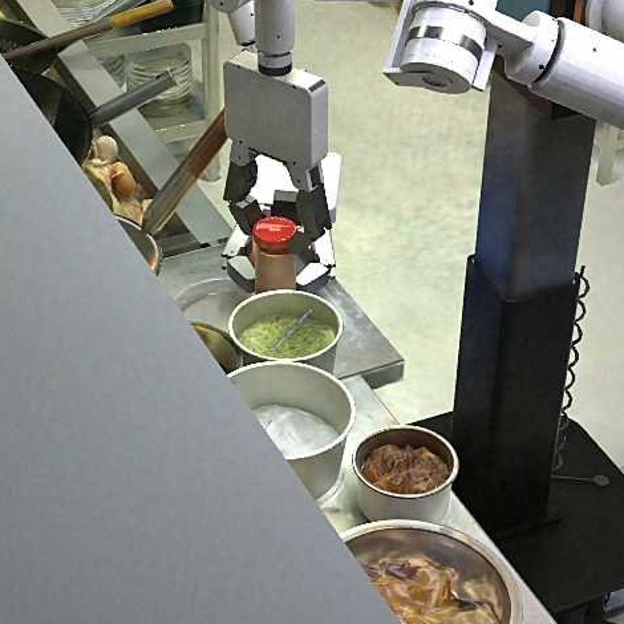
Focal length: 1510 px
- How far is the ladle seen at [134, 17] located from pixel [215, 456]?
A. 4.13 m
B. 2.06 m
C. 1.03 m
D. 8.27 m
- B. 2.06 m
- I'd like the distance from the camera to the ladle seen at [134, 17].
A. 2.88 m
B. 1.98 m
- A. 2.88 m
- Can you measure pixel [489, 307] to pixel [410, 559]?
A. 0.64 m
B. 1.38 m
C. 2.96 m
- A. 0.64 m
